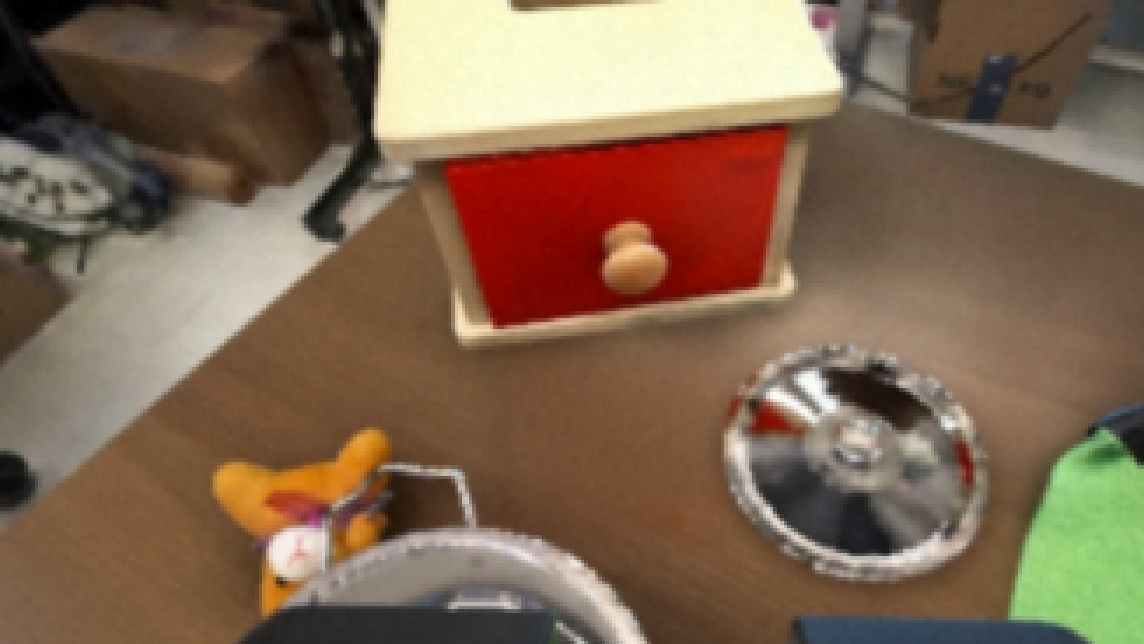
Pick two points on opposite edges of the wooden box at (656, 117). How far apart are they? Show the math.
True span ≈ 14.5 cm
Edge pixels: (375, 138), (839, 104)
Span in pixels = sqrt((839 - 375)^2 + (138 - 104)^2) = 465 px
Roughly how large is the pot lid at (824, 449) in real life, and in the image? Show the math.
True span ≈ 9.7 cm
Edge pixels: (731, 402), (978, 526)
Span in pixels = sqrt((978 - 731)^2 + (526 - 402)^2) = 276 px
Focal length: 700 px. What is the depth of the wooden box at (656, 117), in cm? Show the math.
Distance from the camera = focal length * true span / span in pixels = 700 * 14.5 / 465 = 21.8 cm
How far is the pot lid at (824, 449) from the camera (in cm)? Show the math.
Distance from the camera = focal length * true span / span in pixels = 700 * 9.7 / 276 = 24.6 cm
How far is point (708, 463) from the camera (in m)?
0.264
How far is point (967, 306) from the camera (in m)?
0.311
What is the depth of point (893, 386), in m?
0.284
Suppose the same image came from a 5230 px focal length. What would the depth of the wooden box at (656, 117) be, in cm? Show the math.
Distance from the camera = focal length * true span / span in pixels = 5230 * 14.5 / 465 = 163.1 cm
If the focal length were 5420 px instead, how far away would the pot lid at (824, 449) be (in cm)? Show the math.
Distance from the camera = focal length * true span / span in pixels = 5420 * 9.7 / 276 = 190.5 cm
